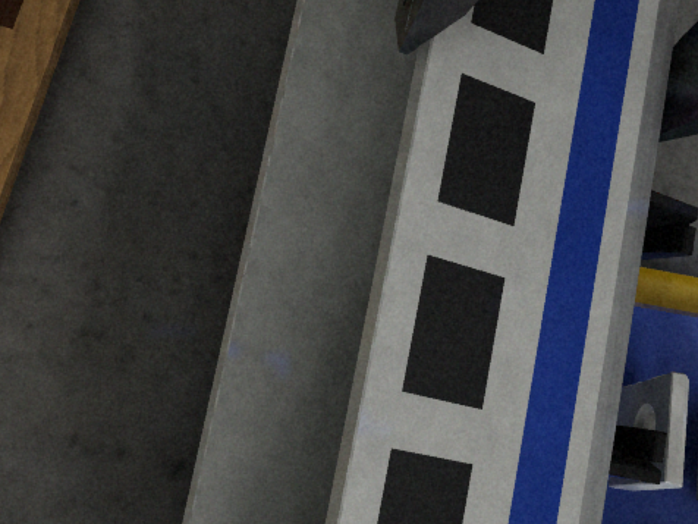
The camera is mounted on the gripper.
Input: In this picture, how far from the camera is the surface at (484, 165) in cm?
Output: 15.6 cm
Input: In this picture, how far from the camera is the surface at (673, 363) in cm?
Output: 23.8 cm
Input: In this picture, how far from the camera is the surface at (619, 166) in cm?
Output: 16.8 cm
Input: In this picture, how far from the camera is the surface at (264, 477) in cm?
Output: 19.7 cm
Input: In this picture, how far from the camera is the surface at (277, 468) in cm?
Output: 19.8 cm
Input: In this picture, how far from the camera is the surface at (76, 269) in cm?
Output: 24.1 cm
